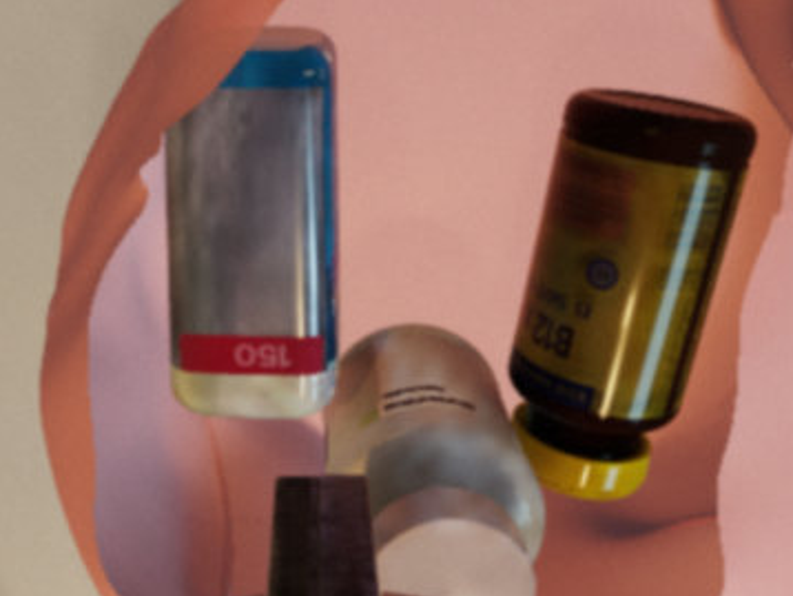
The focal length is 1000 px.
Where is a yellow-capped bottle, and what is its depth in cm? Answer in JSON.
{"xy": [599, 317], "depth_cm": 25.4}
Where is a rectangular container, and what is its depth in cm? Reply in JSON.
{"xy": [266, 191], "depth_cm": 23.1}
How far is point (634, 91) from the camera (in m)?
0.275
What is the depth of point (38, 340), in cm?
31.1
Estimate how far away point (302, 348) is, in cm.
24.2
